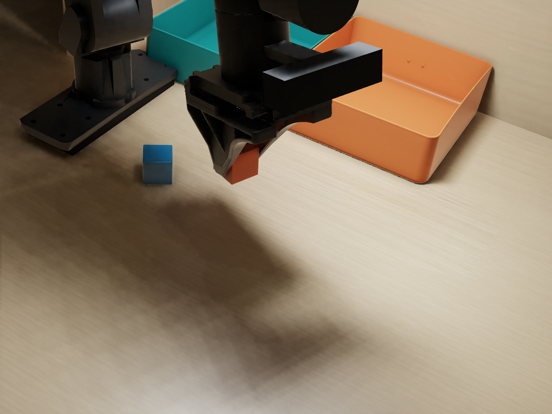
Query: Judging by the image, how wide do you think the blue cube at column 157, row 170 is? [centimeters] Digits only.
Result: 2.9
Query: Find the depth of the blue cube at column 157, row 170. [centimeters] Digits only.
Result: 80.5
